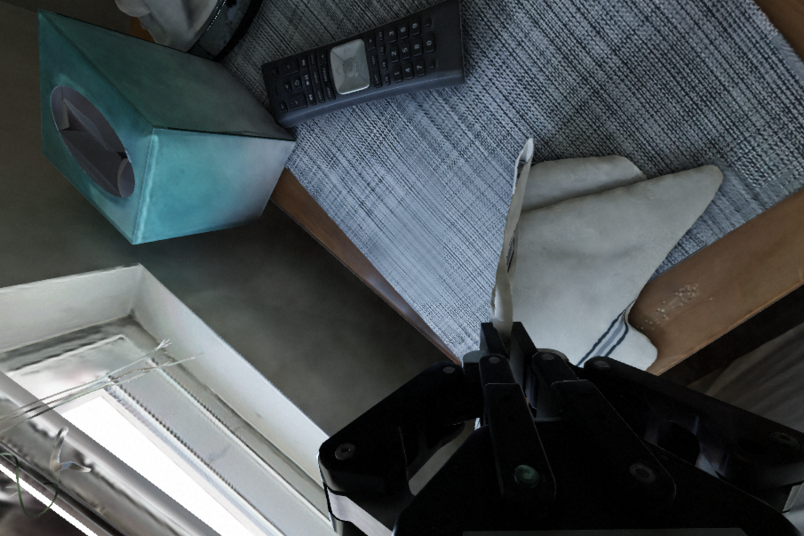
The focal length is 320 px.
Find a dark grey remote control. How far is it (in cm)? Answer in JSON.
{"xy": [329, 81], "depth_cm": 27.0}
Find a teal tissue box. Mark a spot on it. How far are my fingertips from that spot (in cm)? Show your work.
Where the fingertips would meet: at (501, 339), depth ≈ 17.0 cm
Teal tissue box: at (202, 168), depth ≈ 26.5 cm
Ahead = object depth − fingertip depth = 26.5 − 17.0 = 9.5 cm
Right of the fingertips ≈ -22.9 cm
Down from the fingertips ≈ -13.3 cm
Straight-line distance = √(ahead² + right² + down²) = √(9.5² + (-22.9)² + (-13.3)²) = 28.1 cm
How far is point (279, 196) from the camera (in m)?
0.359
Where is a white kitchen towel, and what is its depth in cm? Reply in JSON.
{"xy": [544, 273], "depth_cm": 28.6}
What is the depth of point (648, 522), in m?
0.065
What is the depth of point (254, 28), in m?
0.302
